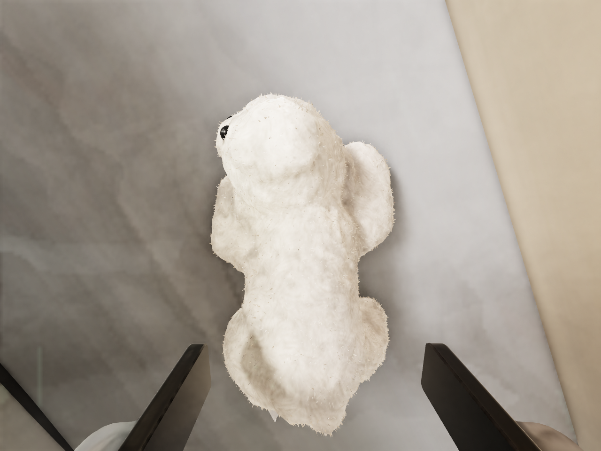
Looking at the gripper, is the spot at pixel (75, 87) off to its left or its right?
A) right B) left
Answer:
B
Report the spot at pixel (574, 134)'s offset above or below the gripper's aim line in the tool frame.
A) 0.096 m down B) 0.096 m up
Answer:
B
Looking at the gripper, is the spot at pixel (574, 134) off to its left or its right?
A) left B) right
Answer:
B
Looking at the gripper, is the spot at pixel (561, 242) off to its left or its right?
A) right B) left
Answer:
A
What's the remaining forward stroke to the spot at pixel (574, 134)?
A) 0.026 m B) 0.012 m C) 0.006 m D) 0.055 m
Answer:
A
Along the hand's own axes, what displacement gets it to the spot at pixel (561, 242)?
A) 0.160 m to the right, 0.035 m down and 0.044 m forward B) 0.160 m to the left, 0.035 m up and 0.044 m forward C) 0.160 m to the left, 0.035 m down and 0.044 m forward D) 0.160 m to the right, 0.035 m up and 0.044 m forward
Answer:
D
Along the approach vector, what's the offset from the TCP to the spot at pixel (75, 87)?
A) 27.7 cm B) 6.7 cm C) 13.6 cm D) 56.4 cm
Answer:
B
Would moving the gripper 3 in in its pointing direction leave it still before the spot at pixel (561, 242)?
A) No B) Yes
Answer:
A
